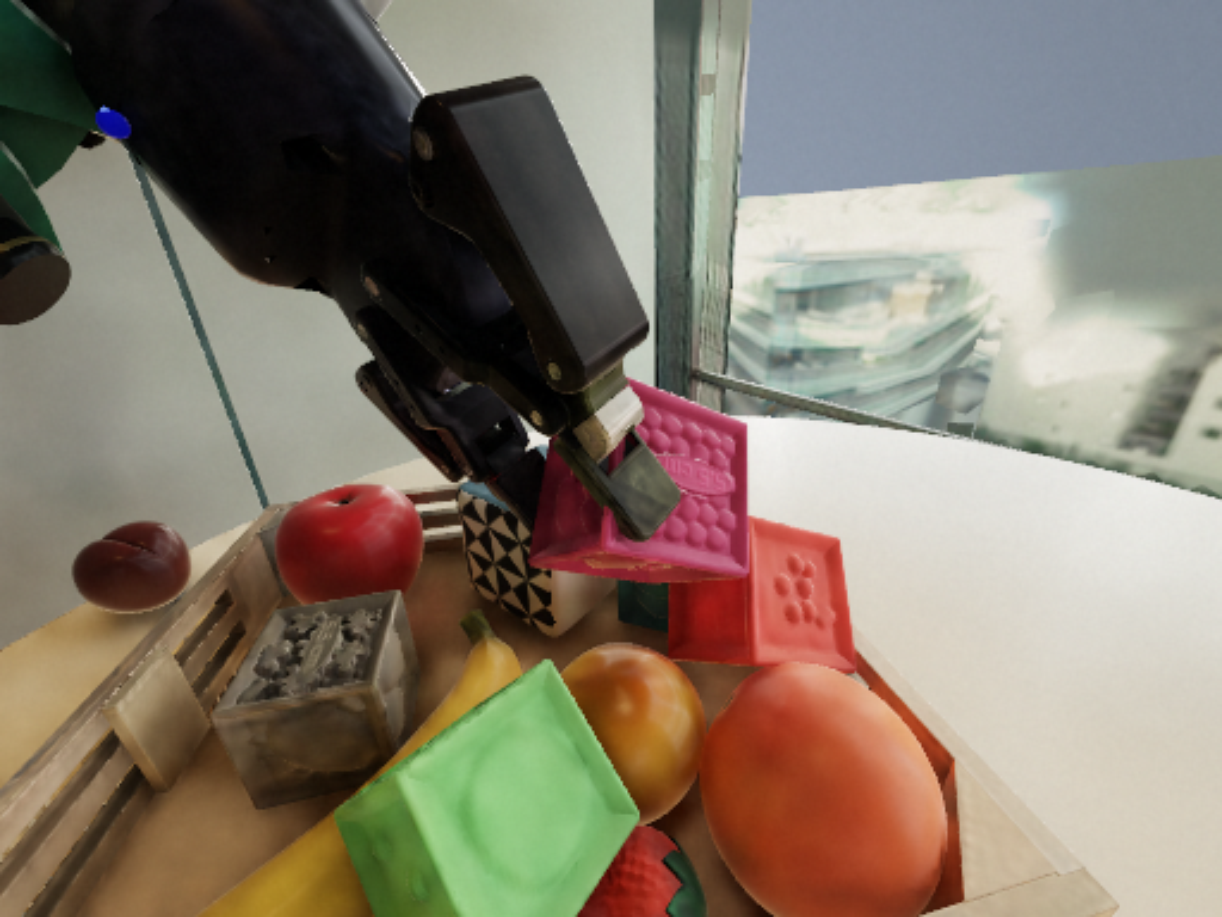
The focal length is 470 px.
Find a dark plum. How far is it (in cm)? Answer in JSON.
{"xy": [108, 564], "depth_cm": 27.3}
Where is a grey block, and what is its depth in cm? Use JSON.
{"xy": [321, 734], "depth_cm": 17.4}
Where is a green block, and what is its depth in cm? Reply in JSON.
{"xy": [557, 805], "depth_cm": 12.8}
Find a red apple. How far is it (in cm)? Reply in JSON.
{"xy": [328, 540], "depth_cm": 23.7}
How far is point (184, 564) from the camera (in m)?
0.30
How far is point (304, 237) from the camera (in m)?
0.13
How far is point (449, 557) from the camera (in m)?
0.33
